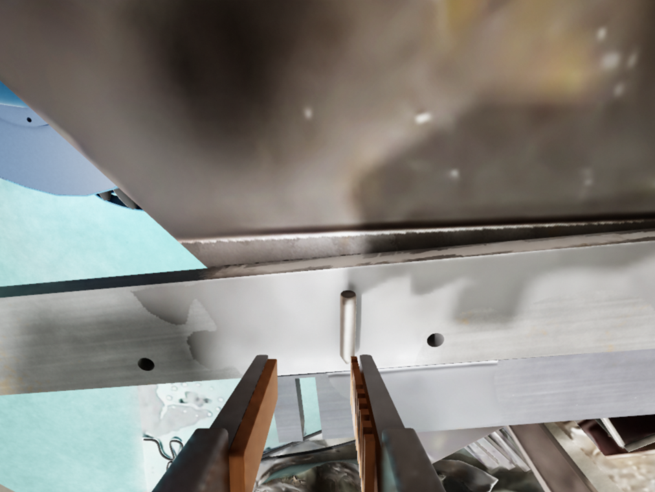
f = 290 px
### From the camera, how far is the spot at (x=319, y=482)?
1.156m

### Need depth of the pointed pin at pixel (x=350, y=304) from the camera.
0.142m

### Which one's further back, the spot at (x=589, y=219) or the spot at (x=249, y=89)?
the spot at (x=589, y=219)

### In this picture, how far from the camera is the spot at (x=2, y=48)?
0.124m

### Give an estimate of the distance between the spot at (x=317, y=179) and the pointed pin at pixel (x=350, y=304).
0.064m

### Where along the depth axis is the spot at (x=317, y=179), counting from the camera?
0.143m

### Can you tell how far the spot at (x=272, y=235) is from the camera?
0.154m

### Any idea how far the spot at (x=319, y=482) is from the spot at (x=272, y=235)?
1.385m

